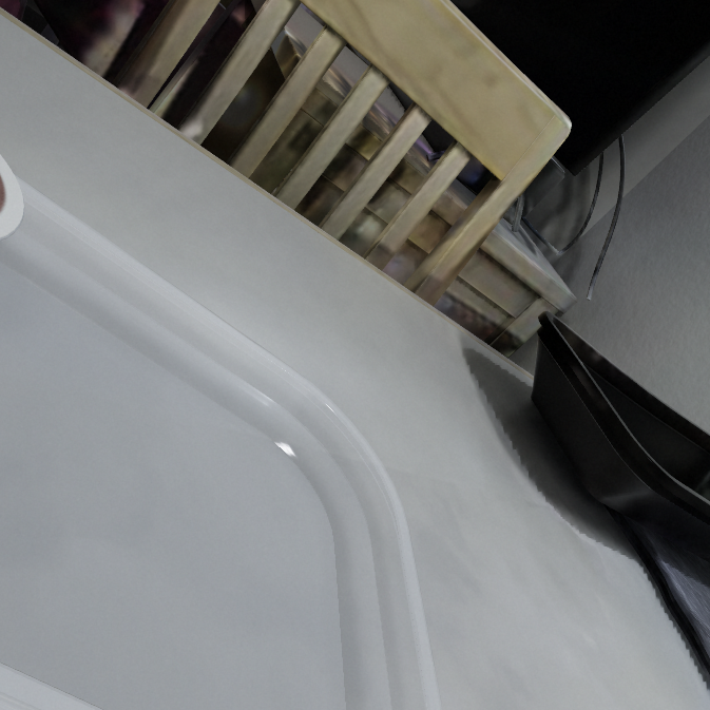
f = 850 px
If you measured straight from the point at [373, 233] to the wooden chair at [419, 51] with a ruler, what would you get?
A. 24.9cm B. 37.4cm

A

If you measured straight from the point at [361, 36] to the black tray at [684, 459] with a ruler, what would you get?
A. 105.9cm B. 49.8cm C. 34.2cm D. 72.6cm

B

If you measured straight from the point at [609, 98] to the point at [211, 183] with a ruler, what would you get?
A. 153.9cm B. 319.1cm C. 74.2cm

C

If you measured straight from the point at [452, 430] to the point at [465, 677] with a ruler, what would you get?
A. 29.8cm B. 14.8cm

B

